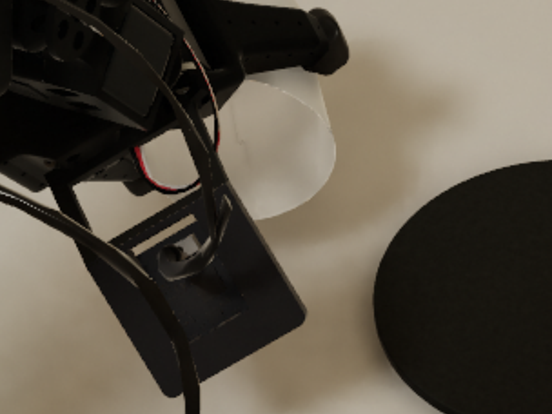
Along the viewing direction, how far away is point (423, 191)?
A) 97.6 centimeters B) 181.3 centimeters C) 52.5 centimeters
A) 97.6 centimeters
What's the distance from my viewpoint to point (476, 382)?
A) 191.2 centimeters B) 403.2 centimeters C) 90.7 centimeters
C) 90.7 centimeters
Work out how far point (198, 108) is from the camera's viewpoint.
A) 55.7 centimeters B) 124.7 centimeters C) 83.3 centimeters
C) 83.3 centimeters
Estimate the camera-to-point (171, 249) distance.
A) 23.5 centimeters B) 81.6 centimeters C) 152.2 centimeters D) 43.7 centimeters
B) 81.6 centimeters
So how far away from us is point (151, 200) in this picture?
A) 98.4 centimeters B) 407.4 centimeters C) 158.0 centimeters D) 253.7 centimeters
A) 98.4 centimeters
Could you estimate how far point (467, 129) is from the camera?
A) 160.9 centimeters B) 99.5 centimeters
B) 99.5 centimeters
